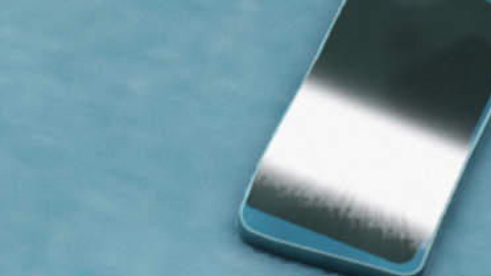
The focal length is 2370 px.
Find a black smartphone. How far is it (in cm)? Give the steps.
Location: (405, 165)
Endpoints: (298, 86), (468, 166)
Apparent span = √((468 - 298)² + (166 - 86)²) = 188 px
Real span ≈ 7.9 cm
Depth = focal length · real span / apparent span = 2370 · 7.9 / 188 = 99.6 cm
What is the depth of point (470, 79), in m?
1.001
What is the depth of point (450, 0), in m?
1.031
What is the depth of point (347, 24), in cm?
101.2
